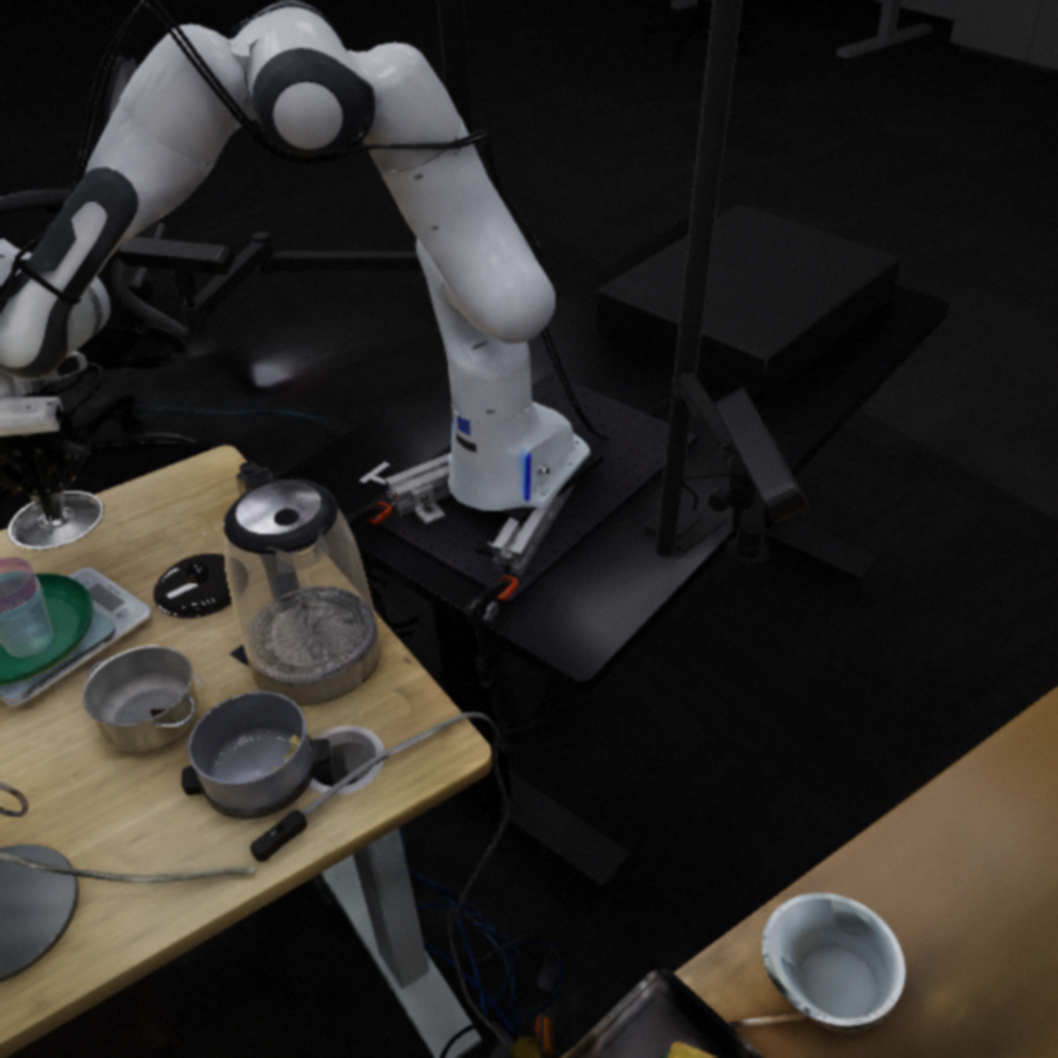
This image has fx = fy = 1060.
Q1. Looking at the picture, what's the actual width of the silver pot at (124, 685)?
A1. 12.7 centimetres.

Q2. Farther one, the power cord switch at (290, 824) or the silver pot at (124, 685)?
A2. The silver pot.

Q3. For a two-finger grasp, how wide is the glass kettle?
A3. 14.7 centimetres.

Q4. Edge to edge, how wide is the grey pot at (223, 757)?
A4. 13.4 centimetres.

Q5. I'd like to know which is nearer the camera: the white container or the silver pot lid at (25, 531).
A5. The white container.

